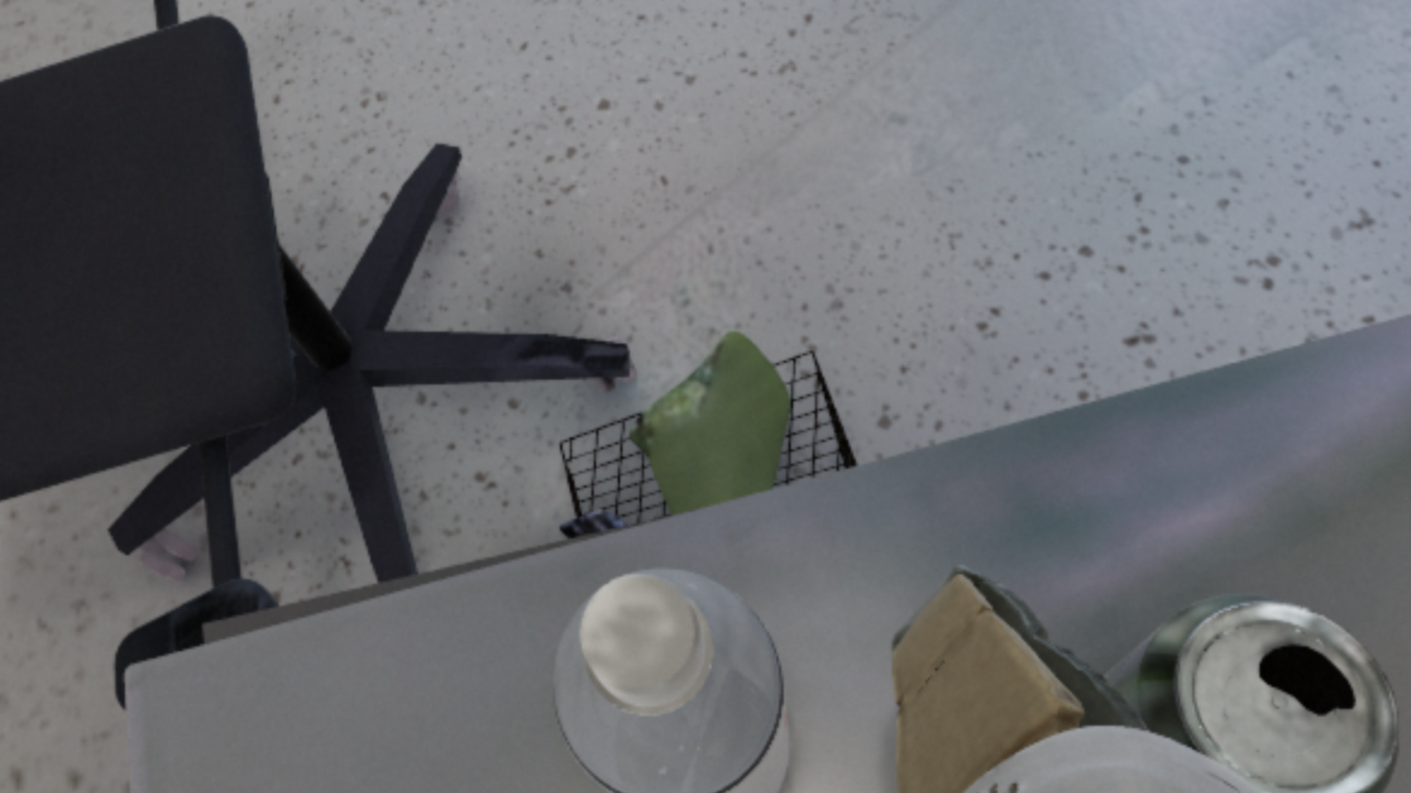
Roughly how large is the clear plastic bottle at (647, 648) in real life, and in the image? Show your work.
Physical size ≈ 3.5 cm
Edges: (593, 594), (694, 695)
Apparent size = √((694 − 593)² + (695 − 594)²) = 143 px
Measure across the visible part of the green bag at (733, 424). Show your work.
Physical size ≈ 18.3 cm
Edges: (661, 493), (781, 380)
Apparent size = √((781 − 661)² + (493 − 380)²) = 165 px
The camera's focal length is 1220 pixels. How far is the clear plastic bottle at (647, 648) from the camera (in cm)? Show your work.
Depth = focal length × physical size / apparent size = 1220 × 3.5 / 143 = 29.9 cm
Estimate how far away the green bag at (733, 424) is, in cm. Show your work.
Depth = focal length × physical size / apparent size = 1220 × 18.3 / 165 = 135.3 cm
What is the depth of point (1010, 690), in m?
0.241
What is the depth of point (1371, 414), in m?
0.471
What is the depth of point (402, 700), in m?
0.494
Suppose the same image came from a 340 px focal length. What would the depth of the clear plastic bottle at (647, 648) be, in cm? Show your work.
Depth = focal length × physical size / apparent size = 340 × 3.5 / 143 = 8.3 cm
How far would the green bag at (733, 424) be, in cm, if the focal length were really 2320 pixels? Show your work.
Depth = focal length × physical size / apparent size = 2320 × 18.3 / 165 = 257.3 cm
